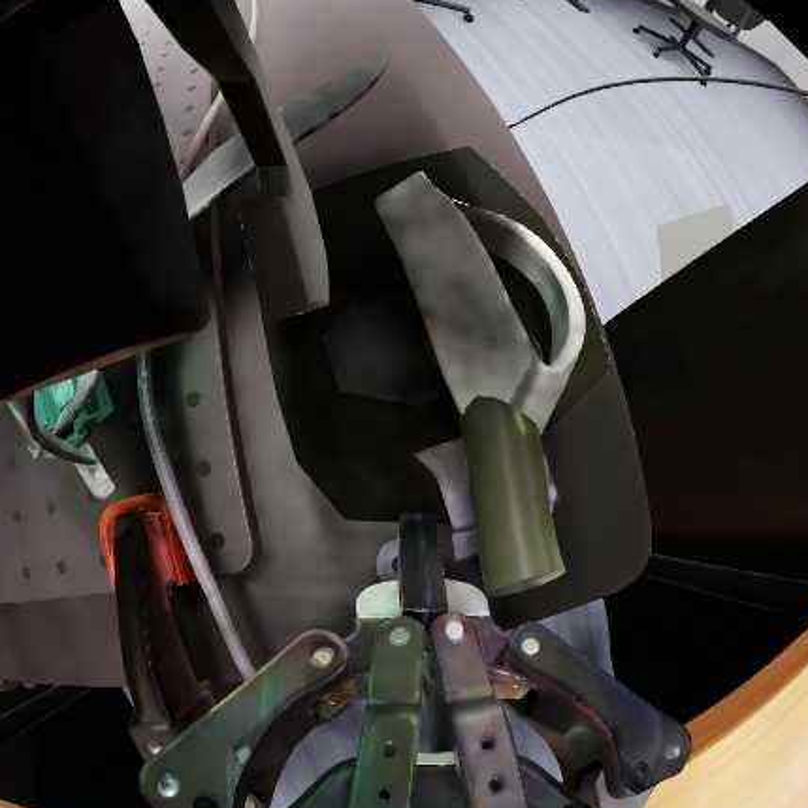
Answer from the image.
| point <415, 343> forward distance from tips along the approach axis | 52 millimetres |
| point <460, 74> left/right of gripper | right |
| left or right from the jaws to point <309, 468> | left |
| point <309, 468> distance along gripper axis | 17 millimetres |
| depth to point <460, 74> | 162 millimetres |
